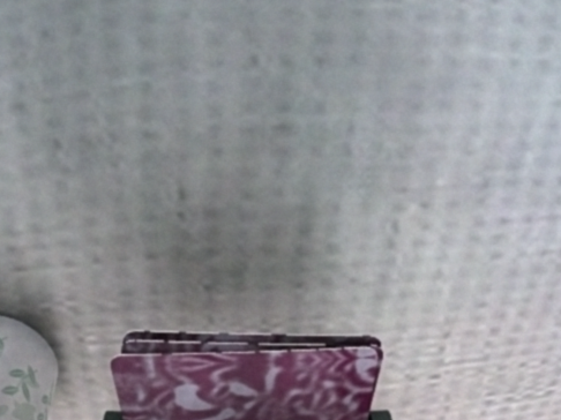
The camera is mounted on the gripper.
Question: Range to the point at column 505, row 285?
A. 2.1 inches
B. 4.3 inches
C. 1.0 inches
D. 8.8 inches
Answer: D

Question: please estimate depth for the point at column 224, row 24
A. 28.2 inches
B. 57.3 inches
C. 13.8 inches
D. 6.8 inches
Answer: D

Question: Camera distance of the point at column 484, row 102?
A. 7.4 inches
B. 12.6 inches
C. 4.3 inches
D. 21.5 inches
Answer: A

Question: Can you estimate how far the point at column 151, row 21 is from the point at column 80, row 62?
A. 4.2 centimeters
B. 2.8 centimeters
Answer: B

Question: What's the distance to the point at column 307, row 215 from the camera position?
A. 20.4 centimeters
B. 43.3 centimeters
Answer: A

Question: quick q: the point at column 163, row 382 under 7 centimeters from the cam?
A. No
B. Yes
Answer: A

